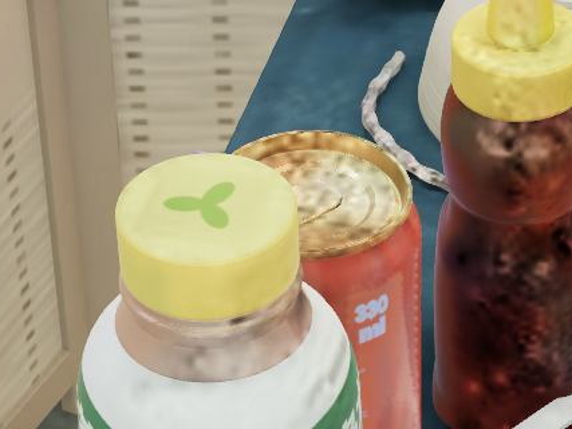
Relative to the camera, the honey bottle at column 484, row 286 sits at a depth of 78 centimetres.
Measured from the camera, pixel column 18, row 182 is 185 centimetres away.
The distance between the lens and pixel column 97, row 70 is 184 centimetres.
From the lens, pixel column 135, row 87 is about 186 centimetres away.
The scene depth at pixel column 379, row 73 is 98 centimetres.
The camera is separated from pixel column 423, row 220 by 91 centimetres.
The depth of pixel column 63, row 14 is 182 centimetres.
The camera is separated from pixel column 10, row 409 by 192 centimetres.
